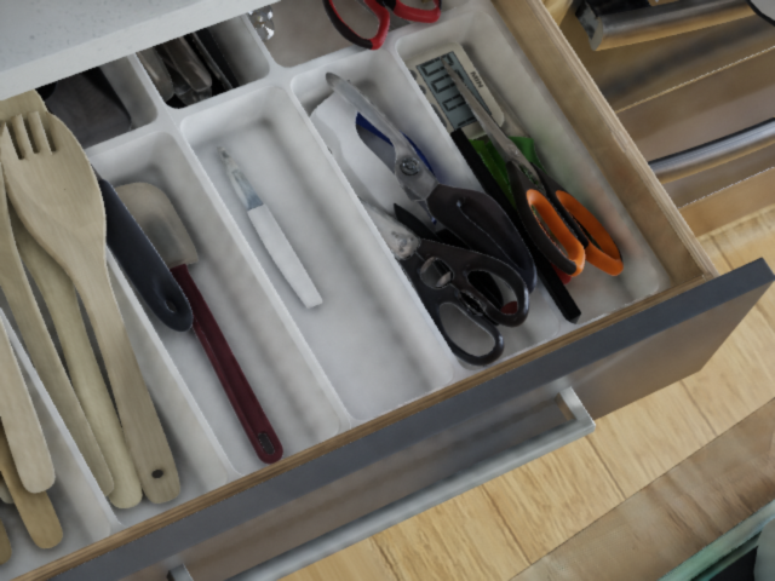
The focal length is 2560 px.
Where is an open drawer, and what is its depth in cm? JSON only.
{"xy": [306, 490], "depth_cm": 168.0}
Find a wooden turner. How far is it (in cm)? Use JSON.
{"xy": [36, 467], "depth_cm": 171.5}
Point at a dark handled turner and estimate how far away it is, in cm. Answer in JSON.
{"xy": [124, 241], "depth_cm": 180.7}
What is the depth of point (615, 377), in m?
1.853
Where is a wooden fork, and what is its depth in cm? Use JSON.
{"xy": [52, 207], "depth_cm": 178.6}
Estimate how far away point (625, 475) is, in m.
2.740
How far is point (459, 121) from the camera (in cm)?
195.3
